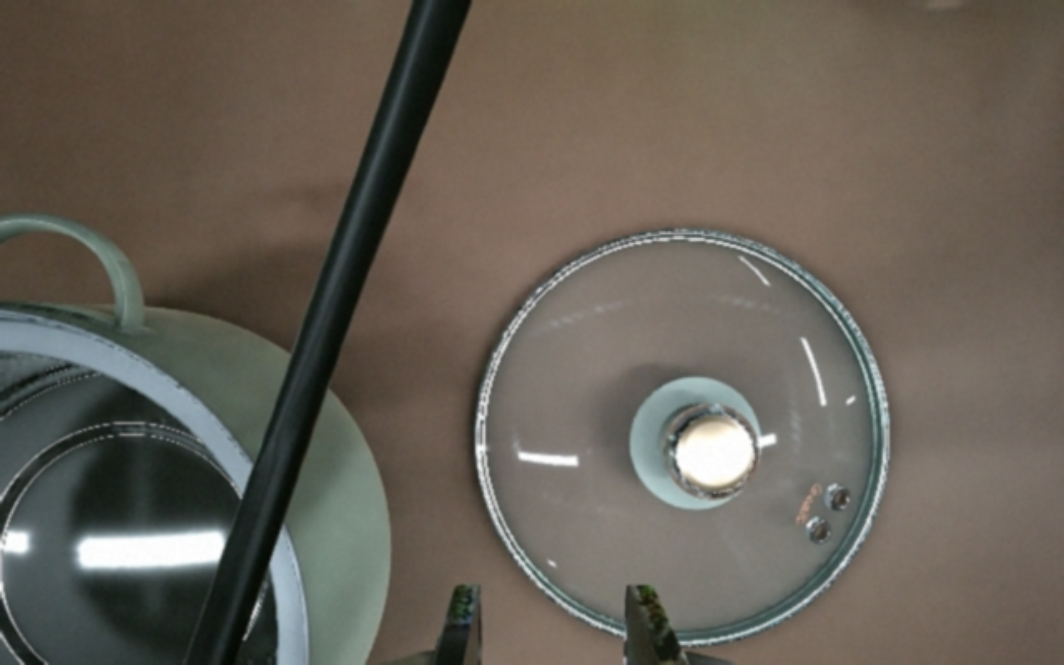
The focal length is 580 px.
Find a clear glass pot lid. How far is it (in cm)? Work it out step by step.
Pixel: (607, 419)
Edge pixels: (477, 403), (887, 470)
Apparent size = sqrt((887 - 477)^2 + (470 - 403)^2) = 415 px
True size ≈ 23.6 cm
Depth = focal length * true size / apparent size = 580 * 23.6 / 415 = 33.0 cm
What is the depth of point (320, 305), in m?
0.065
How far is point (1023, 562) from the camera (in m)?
0.342
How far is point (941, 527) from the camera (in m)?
0.341
